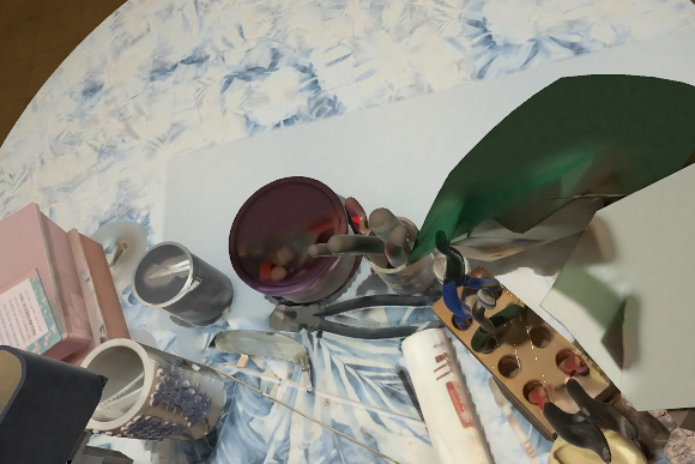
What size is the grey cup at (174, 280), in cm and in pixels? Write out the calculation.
True span: about 12.5 cm
Edges: (137, 262), (229, 308)
Span in pixels = sqrt((229 - 137)^2 + (308 - 262)^2) = 103 px
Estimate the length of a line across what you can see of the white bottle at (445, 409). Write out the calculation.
True span: about 5.0 cm
Edges: (424, 417), (469, 401)
Span in pixels = sqrt((469 - 424)^2 + (417 - 401)^2) = 48 px
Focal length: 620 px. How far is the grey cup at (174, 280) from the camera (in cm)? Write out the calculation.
Depth = focal length * true span / span in pixels = 620 * 12.5 / 103 = 75.2 cm
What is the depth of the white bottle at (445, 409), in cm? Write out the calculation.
Depth = focal length * true span / span in pixels = 620 * 5.0 / 48 = 64.6 cm
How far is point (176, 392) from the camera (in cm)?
65.0
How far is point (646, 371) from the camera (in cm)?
49.4
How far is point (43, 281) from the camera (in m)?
0.74
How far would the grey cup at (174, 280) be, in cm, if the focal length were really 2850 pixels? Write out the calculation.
Depth = focal length * true span / span in pixels = 2850 * 12.5 / 103 = 345.9 cm
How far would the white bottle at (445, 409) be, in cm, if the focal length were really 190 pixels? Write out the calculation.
Depth = focal length * true span / span in pixels = 190 * 5.0 / 48 = 19.8 cm
